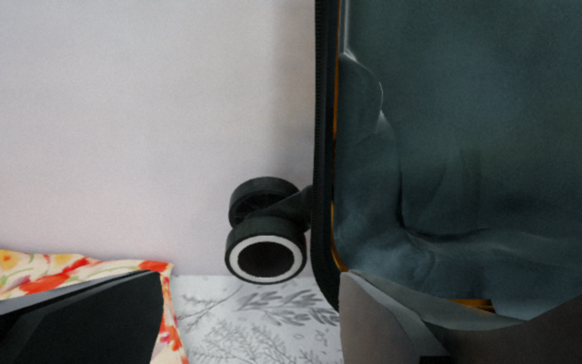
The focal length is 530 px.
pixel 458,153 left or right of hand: Right
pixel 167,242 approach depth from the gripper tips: 235 mm
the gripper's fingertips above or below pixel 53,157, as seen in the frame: Below
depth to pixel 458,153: 306 mm
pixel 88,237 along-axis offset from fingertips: 232 mm
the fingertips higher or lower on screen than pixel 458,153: Lower
